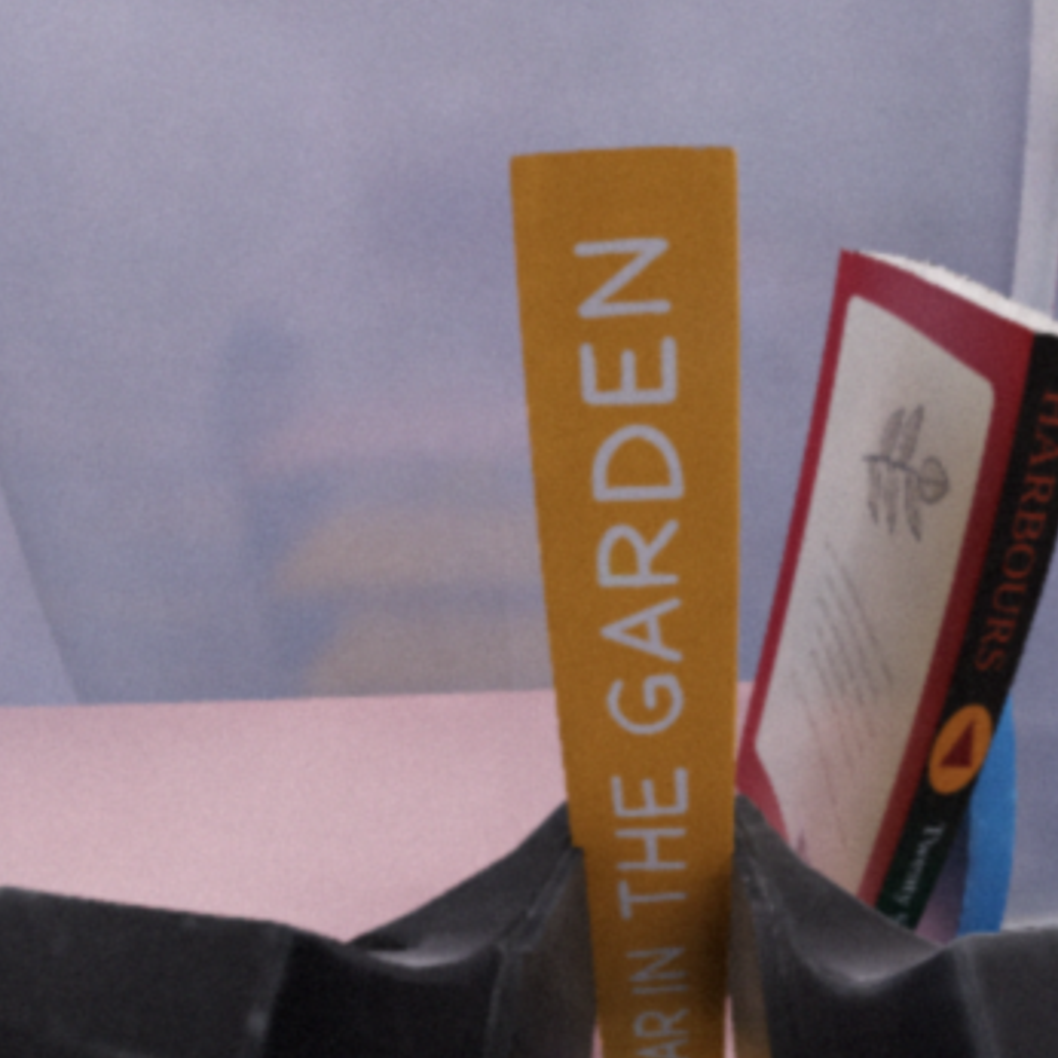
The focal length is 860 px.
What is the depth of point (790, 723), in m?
0.278
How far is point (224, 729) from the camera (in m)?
0.372
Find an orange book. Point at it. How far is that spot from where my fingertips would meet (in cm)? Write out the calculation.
Where the fingertips would meet: pixel (662, 781), depth ≈ 14.4 cm
Orange book: pixel (613, 218), depth ≈ 7.4 cm
Ahead = object depth - fingertip depth = 7.4 - 14.4 = -7.0 cm
Right of the fingertips ≈ -0.5 cm
Down from the fingertips ≈ -6.3 cm
Straight-line distance = sqrt(ahead^2 + right^2 + down^2) = sqrt((-7.0)^2 + (-0.5)^2 + (-6.3)^2) = 9.4 cm
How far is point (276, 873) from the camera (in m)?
0.294
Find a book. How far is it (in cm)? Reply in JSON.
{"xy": [976, 420], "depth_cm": 14.4}
